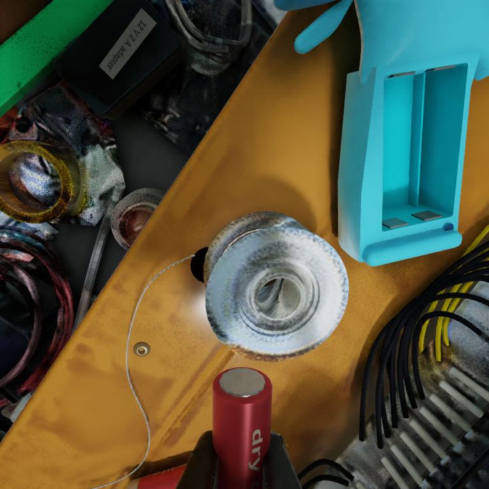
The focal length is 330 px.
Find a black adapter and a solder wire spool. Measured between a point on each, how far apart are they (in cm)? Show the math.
Black adapter: at (140, 47), depth ≈ 20.1 cm
Solder wire spool: at (306, 276), depth ≈ 12.9 cm
Difference in the image plane ≈ 15.7 cm
Depth difference = 20.1 - 12.9 = 7.2 cm
Total distance = √(difference in the image plane² + depth difference²) = √(15.7² + 7.2²) = 17.3 cm
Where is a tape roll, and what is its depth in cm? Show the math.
Pixel: (13, 205)
Edge pixels: (40, 141), (40, 223)
Size in the image = 223 - 141 = 82 px
True size ≈ 5.5 cm
Depth = focal length · true size / size in the image = 330 · 5.5 / 82 = 22.1 cm
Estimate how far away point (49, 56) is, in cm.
20.6
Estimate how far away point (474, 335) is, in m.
0.159
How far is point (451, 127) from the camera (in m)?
0.125
